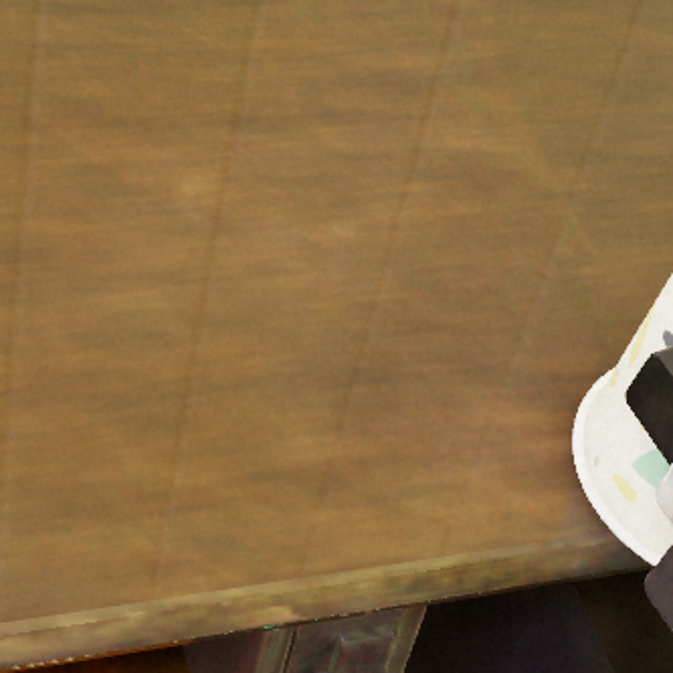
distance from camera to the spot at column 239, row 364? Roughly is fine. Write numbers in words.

fifty-two centimetres

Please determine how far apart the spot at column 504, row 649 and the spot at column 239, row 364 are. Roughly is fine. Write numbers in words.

thirty centimetres

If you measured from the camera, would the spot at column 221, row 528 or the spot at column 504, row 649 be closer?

the spot at column 221, row 528

